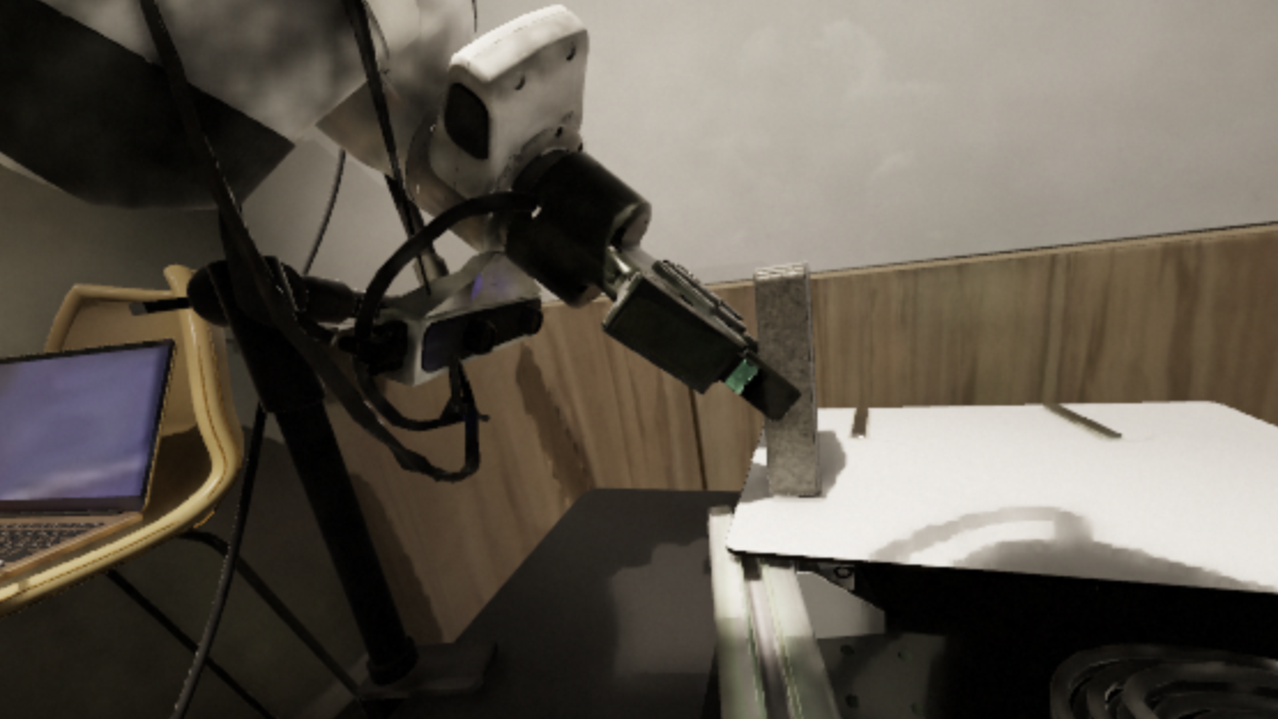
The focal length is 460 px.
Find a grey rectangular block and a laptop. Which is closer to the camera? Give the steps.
Grey rectangular block: pixel (788, 462), depth: about 25.1 cm
Laptop: pixel (77, 434), depth: about 53.9 cm
Compare the depths: 25.1 < 53.9
Closer: grey rectangular block
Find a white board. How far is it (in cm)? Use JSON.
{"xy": [986, 508], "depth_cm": 22.8}
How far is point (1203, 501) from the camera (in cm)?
21.2
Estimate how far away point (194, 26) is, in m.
0.134
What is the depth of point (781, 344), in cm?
23.6
